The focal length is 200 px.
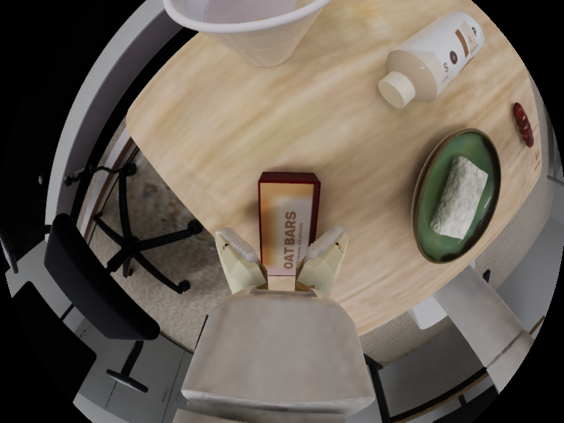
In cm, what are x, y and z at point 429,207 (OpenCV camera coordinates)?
(20.5, -0.6, 21.9)

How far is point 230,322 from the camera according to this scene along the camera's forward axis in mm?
64

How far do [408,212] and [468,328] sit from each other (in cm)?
47.6

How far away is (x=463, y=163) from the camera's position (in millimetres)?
165

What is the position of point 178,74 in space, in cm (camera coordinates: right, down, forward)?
(-12.4, -16.3, 17.0)

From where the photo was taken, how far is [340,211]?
0.240 m

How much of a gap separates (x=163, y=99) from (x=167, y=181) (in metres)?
0.108

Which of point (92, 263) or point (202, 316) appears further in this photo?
point (202, 316)

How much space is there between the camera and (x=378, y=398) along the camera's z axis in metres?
0.976

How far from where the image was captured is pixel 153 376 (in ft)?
2.676

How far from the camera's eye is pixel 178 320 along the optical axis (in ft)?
3.511

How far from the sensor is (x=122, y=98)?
478 millimetres

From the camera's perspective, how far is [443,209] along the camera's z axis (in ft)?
0.652

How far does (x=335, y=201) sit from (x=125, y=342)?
5.245 ft

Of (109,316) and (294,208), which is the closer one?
(294,208)

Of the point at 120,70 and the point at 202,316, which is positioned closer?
the point at 120,70

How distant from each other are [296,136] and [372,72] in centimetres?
12.3
